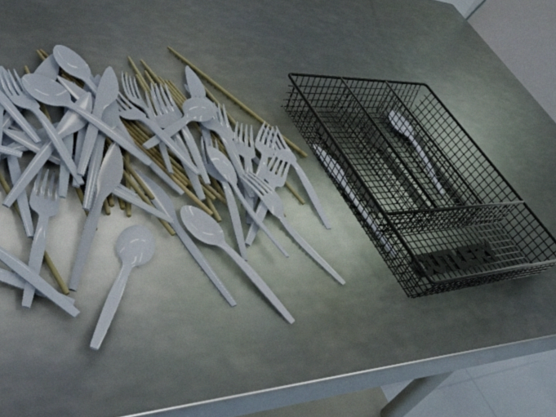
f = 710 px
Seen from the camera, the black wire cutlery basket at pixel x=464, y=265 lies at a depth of eighty-three centimetres.
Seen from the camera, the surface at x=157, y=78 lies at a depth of eighty-one centimetres.
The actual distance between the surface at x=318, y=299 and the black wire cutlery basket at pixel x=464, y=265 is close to twenty-three centimetres.
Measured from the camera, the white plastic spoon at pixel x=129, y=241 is sixty-two centimetres away.
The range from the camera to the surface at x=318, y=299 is sixty-nine centimetres.
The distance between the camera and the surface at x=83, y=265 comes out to fifty-eight centimetres.
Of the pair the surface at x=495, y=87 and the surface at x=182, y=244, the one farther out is the surface at x=495, y=87.
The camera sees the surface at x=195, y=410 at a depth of fifty-five centimetres.
